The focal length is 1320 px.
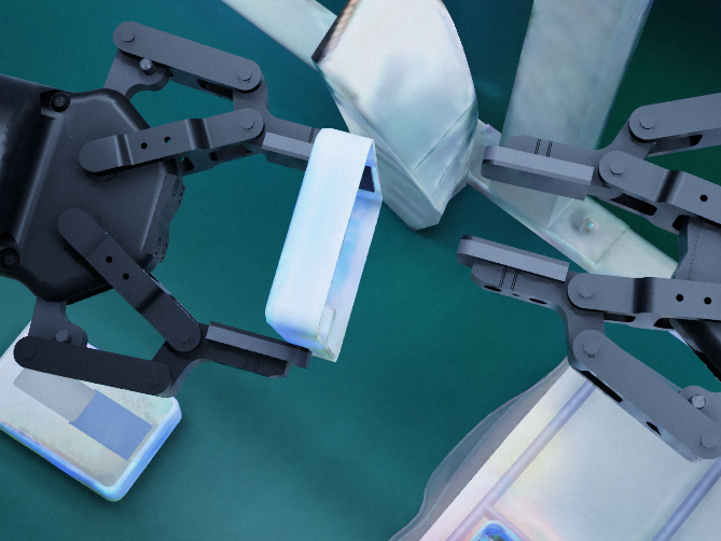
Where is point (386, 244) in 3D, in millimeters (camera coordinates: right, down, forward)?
(16, -17, 834)

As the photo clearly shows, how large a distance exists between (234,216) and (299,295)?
42.9cm

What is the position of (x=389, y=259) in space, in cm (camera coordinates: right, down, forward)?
(1.8, -0.7, 83.0)

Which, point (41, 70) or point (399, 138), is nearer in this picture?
point (399, 138)

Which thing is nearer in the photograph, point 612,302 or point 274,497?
point 612,302

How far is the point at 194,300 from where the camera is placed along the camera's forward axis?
815 mm

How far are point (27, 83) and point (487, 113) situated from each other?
1.494ft

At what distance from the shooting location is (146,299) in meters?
0.48

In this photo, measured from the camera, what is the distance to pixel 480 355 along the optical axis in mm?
802

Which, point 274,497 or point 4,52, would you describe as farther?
point 4,52

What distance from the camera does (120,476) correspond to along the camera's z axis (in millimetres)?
745

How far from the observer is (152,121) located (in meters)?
0.87

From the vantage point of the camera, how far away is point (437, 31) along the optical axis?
0.79 meters

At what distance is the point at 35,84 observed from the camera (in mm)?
496

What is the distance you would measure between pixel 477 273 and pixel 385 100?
35.3cm

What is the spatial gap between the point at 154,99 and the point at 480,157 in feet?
0.72

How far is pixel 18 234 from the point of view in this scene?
0.49 m
